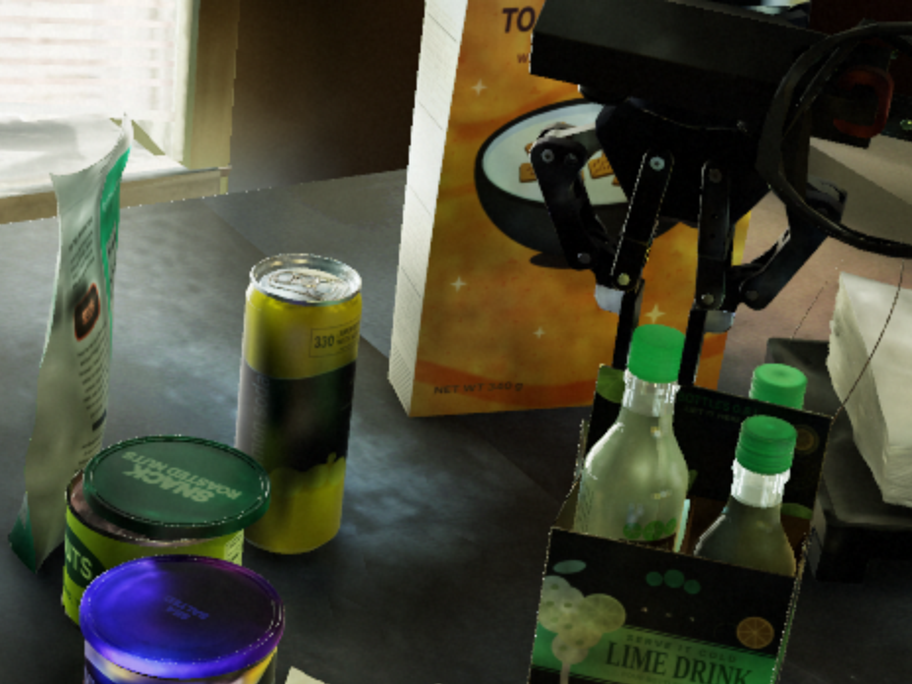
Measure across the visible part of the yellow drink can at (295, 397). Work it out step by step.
Actual size ≈ 15.1 cm
Edges: (282, 553), (307, 255)
Size in the image = √((307 - 282)² + (553 - 255)²) = 299 px
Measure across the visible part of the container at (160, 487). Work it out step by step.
Actual size ≈ 8.9 cm
Edges: (82, 487), (270, 487)
Size in the image = 270 - 82 = 188 px
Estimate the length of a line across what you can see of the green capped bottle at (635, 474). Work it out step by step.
Actual size ≈ 7.4 cm
Edges: (623, 540), (654, 383)
Size in the image = √((654 - 623)² + (540 - 383)²) = 160 px
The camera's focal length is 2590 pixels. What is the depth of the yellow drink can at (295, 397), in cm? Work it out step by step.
Depth = focal length × actual size / size in the image = 2590 × 15.1 / 299 = 130.8 cm
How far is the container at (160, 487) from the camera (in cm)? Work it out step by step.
Depth = focal length × actual size / size in the image = 2590 × 8.9 / 188 = 122.6 cm
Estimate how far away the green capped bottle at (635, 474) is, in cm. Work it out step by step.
Depth = focal length × actual size / size in the image = 2590 × 7.4 / 160 = 119.8 cm
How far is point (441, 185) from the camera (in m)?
1.389
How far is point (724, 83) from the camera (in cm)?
96.5
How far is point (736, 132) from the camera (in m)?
1.066
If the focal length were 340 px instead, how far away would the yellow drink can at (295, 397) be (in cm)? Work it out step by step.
Depth = focal length × actual size / size in the image = 340 × 15.1 / 299 = 17.2 cm
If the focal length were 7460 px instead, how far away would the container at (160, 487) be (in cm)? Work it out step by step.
Depth = focal length × actual size / size in the image = 7460 × 8.9 / 188 = 353.2 cm
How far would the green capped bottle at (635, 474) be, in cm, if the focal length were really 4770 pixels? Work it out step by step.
Depth = focal length × actual size / size in the image = 4770 × 7.4 / 160 = 220.6 cm
